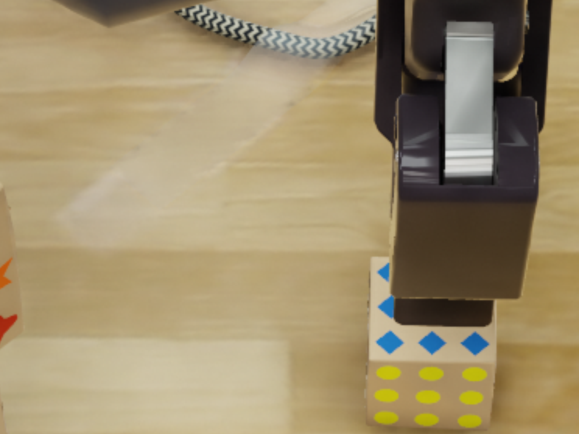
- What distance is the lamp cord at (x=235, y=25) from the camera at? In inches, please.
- 36.2 inches
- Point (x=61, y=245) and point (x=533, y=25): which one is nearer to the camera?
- Point (x=533, y=25)
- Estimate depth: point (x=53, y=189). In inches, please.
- 35.3 inches
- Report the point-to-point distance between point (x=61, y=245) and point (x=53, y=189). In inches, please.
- 0.7 inches
